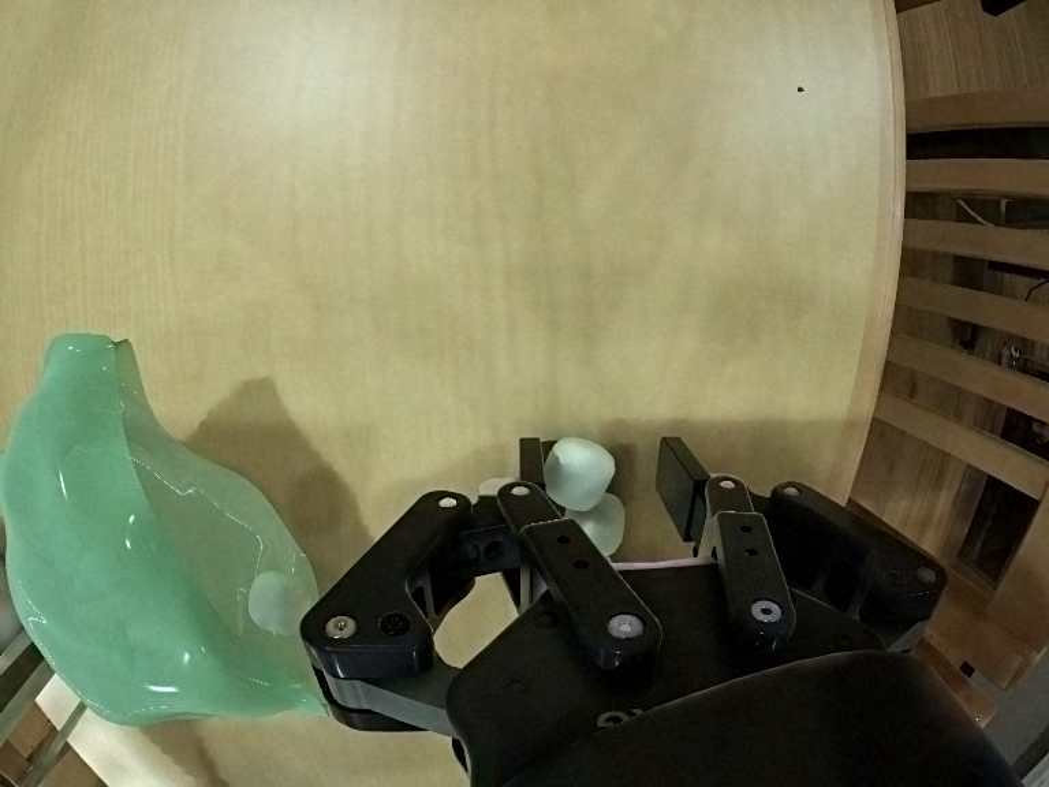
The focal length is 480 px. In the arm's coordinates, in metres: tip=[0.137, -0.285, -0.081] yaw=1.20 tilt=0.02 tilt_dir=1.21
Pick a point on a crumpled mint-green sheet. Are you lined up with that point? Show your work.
Crumpled mint-green sheet: pixel (179, 536)
Spot straight below the gripper: (593, 448)
Error right in the picture ≈ -0.198 m
Error up in the picture ≈ -0.053 m
Picture right, in the arm's axes = (cos(yaw), sin(yaw)) = (cos(1.20), sin(1.20)) = (0.362, 0.932)
Picture up, in the arm's axes = (-sin(yaw), cos(yaw)) = (-0.932, 0.362)
Move = error right × picture right + error up × picture up = -0.198 × (0.362, 0.932) + (-0.053) × (-0.932, 0.362) = (-0.022, -0.204) m
Target = tip + move = (0.137, -0.285) + (-0.022, -0.204) = (0.115, -0.489) m
Distance to move = √((-0.022)² + (-0.204)²) = 0.205 m
Lined up (within 0.02 m)? 0.205 ≥ 0.02, so no
